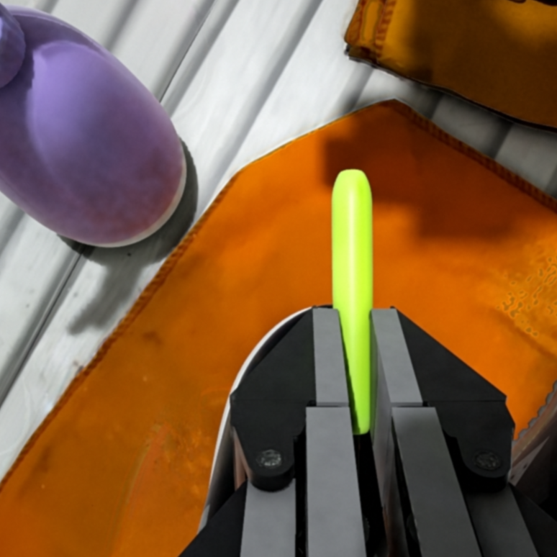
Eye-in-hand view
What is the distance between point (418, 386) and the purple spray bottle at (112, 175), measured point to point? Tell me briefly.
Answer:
Close to 17.7cm.
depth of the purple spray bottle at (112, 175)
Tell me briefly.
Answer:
Depth: 25.6cm.
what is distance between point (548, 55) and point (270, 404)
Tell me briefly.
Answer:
The distance is about 30.1cm.
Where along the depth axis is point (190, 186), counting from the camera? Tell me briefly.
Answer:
Somewhere near 34.3cm.
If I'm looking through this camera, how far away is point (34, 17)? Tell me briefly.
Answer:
Maybe 21.5cm.
